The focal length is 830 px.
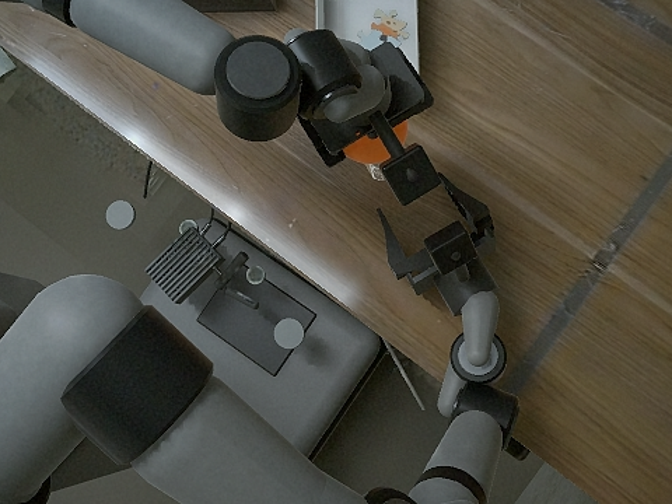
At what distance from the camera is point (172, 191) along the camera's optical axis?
193.5 cm

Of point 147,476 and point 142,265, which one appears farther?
point 142,265

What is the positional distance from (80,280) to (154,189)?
4.780 ft

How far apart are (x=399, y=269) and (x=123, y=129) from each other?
0.409 metres

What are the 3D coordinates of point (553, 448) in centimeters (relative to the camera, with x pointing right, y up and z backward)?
(24.2, -21.8, -91.4)

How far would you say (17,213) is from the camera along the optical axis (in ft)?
6.493

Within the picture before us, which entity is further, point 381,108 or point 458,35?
point 458,35

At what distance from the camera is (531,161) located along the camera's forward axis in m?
0.963

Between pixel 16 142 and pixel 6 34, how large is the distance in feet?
3.252

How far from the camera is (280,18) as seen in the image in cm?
103.0

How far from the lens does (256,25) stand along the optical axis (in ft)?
3.388

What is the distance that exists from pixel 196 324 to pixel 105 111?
70.7 cm

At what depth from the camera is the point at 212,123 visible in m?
1.022

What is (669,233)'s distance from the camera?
3.053ft

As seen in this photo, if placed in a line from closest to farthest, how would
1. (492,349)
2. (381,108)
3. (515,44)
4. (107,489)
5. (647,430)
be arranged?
(381,108)
(492,349)
(647,430)
(515,44)
(107,489)

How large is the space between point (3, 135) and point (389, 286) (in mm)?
1400

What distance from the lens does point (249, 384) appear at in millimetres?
1641

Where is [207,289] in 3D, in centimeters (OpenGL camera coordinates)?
(-26.0, -7.5, -168.0)

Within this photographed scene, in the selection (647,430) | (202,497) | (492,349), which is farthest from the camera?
(647,430)

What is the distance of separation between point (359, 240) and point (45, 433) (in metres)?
0.524

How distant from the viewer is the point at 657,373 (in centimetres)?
91.1

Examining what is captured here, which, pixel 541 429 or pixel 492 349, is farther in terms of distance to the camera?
pixel 541 429

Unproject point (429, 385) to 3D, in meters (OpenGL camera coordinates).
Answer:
(0.203, -0.291, -1.794)
